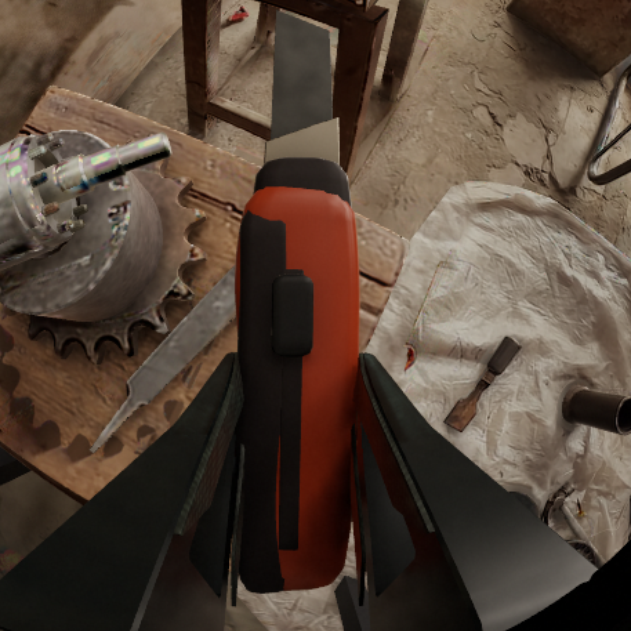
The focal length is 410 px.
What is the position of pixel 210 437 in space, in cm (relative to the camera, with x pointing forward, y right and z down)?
(6.8, -1.8, 2.1)

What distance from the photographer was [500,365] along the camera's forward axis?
0.688 m

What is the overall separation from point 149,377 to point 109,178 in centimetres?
12.9

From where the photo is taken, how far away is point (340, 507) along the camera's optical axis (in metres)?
0.098

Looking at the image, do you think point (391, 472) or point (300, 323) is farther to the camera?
point (300, 323)

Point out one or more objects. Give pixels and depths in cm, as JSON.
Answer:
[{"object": "dark metal pipe", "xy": [608, 406], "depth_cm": 59.7}, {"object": "grey flat file", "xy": [162, 363], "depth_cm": 23.7}]

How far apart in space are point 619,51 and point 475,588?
116.7 cm

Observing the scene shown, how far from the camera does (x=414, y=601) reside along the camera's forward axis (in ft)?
0.177

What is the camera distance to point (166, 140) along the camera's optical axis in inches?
5.89

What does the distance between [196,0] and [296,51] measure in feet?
1.407

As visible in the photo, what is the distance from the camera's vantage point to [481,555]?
0.044 metres

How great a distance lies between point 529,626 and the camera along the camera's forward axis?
0.45 inches

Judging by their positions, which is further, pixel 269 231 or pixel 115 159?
pixel 115 159

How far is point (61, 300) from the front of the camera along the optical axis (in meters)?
0.170

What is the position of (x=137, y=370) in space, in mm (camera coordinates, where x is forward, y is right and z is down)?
(235, -108, 35)

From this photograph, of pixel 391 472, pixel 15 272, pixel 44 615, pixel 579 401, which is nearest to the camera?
pixel 44 615

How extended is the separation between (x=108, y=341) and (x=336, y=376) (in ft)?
0.625

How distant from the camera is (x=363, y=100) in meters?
0.457
